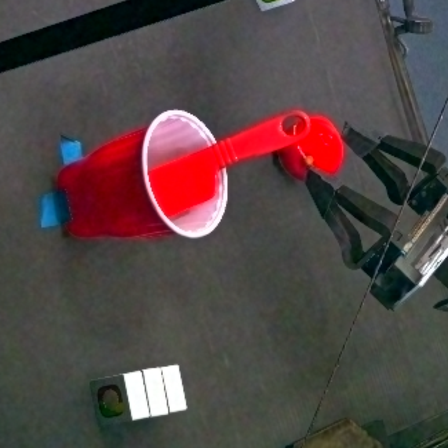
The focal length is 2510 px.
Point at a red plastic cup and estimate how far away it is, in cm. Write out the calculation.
Position in the image: (99, 210)
Opposite edges: (140, 128), (143, 238)
Size in pixels = √((143 - 140)² + (238 - 128)²) = 110 px
Actual size ≈ 8.5 cm
Distance = focal length × actual size / size in pixels = 2510 × 8.5 / 110 = 194.0 cm
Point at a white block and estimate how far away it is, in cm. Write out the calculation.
Position in the image: (172, 378)
Opposite edges: (169, 366), (177, 412)
Size in pixels = √((177 - 169)² + (412 - 366)²) = 47 px
Actual size ≈ 3.6 cm
Distance = focal length × actual size / size in pixels = 2510 × 3.6 / 47 = 192.3 cm
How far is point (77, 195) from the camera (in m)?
1.955
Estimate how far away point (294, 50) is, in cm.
226.0
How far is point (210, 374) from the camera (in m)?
2.073
